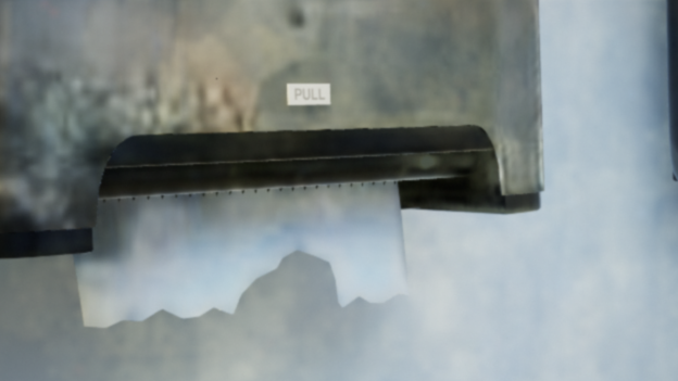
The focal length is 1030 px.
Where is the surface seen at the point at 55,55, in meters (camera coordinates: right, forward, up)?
(-0.113, 0.412, 0.054)

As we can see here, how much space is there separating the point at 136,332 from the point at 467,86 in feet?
0.914

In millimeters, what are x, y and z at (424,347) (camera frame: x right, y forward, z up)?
(65, 785, -120)

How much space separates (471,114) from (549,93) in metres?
0.347

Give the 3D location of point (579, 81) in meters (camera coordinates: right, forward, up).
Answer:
(0.202, 0.869, 0.091)

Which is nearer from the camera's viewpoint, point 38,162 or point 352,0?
point 38,162

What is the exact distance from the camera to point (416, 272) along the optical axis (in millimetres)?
780

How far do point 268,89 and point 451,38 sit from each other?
0.108 meters

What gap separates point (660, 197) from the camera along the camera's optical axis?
3.038 feet

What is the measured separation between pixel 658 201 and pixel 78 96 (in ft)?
2.112

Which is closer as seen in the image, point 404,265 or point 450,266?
point 404,265

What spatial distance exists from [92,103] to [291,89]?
90mm

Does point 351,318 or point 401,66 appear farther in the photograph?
point 351,318

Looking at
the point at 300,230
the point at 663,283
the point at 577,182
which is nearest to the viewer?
the point at 300,230

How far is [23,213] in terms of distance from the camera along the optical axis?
1.338ft

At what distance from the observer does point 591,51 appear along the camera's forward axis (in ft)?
2.873

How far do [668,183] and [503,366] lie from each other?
0.244 metres

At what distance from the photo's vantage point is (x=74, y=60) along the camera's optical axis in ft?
1.361

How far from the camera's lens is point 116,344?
653 millimetres

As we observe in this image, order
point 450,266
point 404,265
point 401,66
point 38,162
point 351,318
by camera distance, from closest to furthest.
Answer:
point 38,162
point 401,66
point 404,265
point 351,318
point 450,266

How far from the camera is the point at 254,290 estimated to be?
0.706 m

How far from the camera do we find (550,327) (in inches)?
33.70

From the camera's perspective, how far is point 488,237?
0.818 m
